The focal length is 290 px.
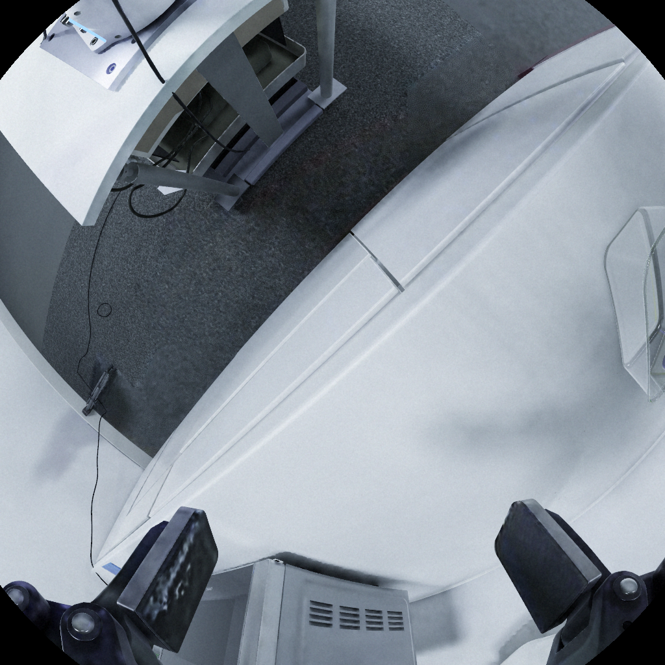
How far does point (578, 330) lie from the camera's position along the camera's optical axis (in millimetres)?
173

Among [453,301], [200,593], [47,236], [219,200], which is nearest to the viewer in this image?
[200,593]

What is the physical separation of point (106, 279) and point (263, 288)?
0.804m

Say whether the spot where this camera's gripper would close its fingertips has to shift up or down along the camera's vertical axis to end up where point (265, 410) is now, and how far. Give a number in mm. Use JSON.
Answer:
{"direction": "down", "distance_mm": 24}

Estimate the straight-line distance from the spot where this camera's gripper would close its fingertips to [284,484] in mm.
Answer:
187

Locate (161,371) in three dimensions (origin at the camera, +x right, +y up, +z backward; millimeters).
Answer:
(-846, -194, -1242)

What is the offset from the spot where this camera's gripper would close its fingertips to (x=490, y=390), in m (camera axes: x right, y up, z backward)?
(0.112, 0.011, -0.118)

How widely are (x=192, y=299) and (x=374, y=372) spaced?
1.108 meters

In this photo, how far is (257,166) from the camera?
83.0 cm

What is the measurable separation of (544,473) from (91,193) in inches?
26.17

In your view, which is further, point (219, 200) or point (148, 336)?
point (148, 336)

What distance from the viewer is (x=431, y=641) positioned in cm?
32.3

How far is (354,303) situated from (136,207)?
117.2 centimetres

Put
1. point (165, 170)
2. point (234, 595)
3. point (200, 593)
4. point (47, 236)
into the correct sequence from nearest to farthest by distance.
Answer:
point (200, 593)
point (234, 595)
point (165, 170)
point (47, 236)

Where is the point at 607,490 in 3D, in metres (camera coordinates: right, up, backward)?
(0.515, -0.296, -0.301)

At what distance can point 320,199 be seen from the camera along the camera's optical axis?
0.948m

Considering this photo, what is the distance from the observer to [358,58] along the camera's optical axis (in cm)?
71.5

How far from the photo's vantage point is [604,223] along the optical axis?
0.451 ft

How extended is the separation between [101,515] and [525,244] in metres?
1.939

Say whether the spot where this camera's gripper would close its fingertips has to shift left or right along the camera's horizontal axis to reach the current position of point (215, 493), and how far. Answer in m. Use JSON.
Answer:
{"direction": "left", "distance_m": 0.128}

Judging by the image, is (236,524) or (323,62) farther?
(323,62)

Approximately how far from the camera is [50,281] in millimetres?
1038

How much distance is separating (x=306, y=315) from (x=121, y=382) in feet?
4.702

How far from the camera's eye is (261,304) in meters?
1.108

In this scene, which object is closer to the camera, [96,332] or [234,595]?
[234,595]

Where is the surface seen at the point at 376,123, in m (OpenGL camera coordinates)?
(0.156, 0.744, -0.831)

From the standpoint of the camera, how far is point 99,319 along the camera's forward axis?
1130 mm
